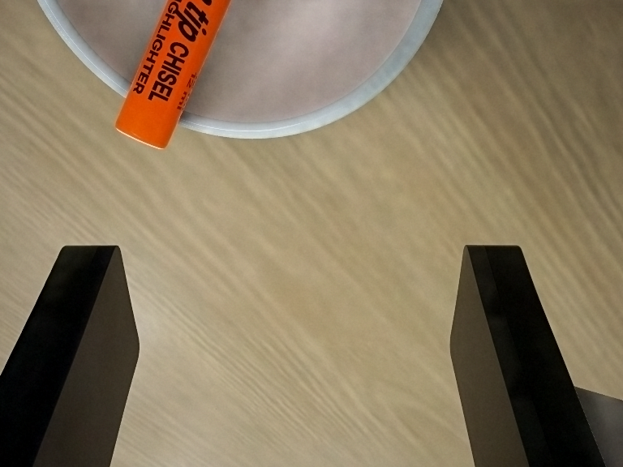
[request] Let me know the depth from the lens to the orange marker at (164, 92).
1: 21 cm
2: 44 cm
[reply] 1: 21 cm
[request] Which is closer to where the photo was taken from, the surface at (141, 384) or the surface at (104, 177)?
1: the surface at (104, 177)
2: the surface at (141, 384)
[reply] 1: the surface at (104, 177)
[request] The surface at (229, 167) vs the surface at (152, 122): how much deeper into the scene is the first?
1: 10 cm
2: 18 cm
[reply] 1: 10 cm
